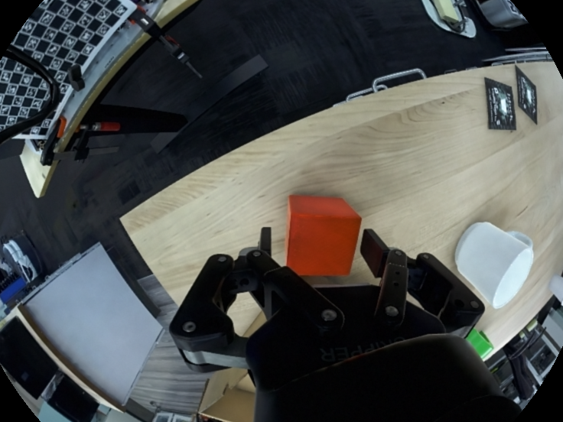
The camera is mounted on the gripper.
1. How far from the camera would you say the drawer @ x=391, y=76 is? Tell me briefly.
That's 25.4 cm.
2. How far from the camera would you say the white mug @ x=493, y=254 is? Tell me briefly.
That's 14.9 cm.
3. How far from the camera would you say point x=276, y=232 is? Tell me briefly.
That's 20.9 cm.
